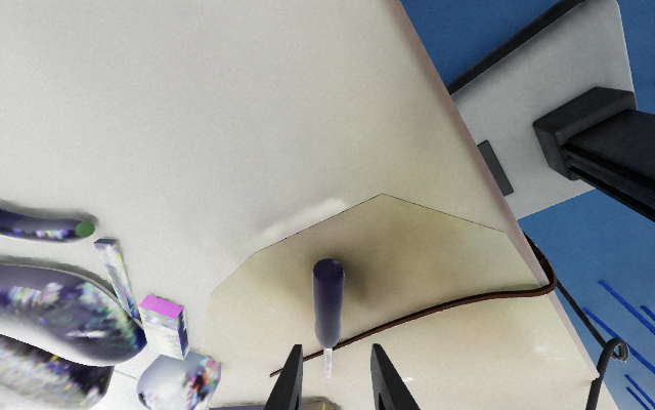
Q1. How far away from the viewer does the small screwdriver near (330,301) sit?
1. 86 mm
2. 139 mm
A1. 1

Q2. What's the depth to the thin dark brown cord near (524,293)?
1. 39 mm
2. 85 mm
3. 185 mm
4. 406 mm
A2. 2

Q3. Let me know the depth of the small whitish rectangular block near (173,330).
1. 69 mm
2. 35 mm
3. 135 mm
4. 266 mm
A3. 3

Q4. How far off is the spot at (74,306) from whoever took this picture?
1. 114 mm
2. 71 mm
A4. 1

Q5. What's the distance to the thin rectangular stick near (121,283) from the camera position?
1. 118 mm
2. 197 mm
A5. 1

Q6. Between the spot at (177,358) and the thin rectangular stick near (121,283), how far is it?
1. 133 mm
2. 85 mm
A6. 2

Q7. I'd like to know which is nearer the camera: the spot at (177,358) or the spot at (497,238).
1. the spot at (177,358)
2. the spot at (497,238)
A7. 2

